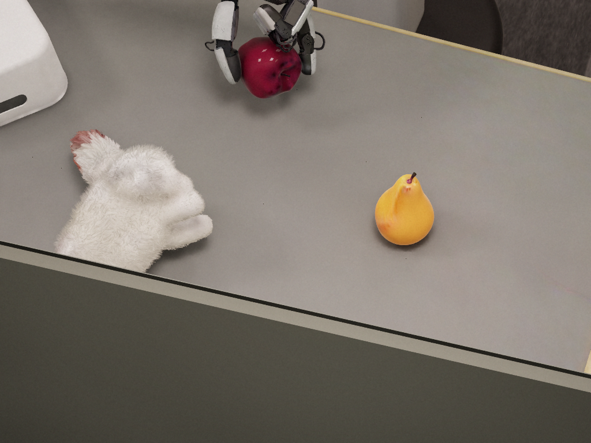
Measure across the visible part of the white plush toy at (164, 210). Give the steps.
True size ~ 15.8 cm
Endpoints: (83, 192), (212, 221)
Size in the image = sqrt((212 - 83)**2 + (221 - 192)**2) = 132 px
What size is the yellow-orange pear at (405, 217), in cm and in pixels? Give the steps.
True size ~ 7.5 cm
Endpoints: (390, 187), (417, 241)
Size in the image = sqrt((417 - 390)**2 + (241 - 187)**2) = 60 px
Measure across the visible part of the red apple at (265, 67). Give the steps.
True size ~ 7.6 cm
Endpoints: (241, 70), (301, 63)
Size in the image = sqrt((301 - 241)**2 + (70 - 63)**2) = 60 px
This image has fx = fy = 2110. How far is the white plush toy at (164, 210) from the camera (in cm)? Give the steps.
Depth = focal length * true size / size in the image = 2110 * 15.8 / 132 = 252.6 cm
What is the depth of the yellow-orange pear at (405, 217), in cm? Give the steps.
Depth = focal length * true size / size in the image = 2110 * 7.5 / 60 = 263.8 cm
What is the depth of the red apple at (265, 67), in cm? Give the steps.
Depth = focal length * true size / size in the image = 2110 * 7.6 / 60 = 267.3 cm
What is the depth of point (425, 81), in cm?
272.8
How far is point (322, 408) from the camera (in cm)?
204.9
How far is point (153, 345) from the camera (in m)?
2.045
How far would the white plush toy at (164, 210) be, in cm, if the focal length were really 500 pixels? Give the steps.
Depth = focal length * true size / size in the image = 500 * 15.8 / 132 = 59.8 cm
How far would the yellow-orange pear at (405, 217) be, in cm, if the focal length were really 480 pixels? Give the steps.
Depth = focal length * true size / size in the image = 480 * 7.5 / 60 = 60.0 cm
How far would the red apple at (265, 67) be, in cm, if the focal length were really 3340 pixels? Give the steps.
Depth = focal length * true size / size in the image = 3340 * 7.6 / 60 = 423.1 cm
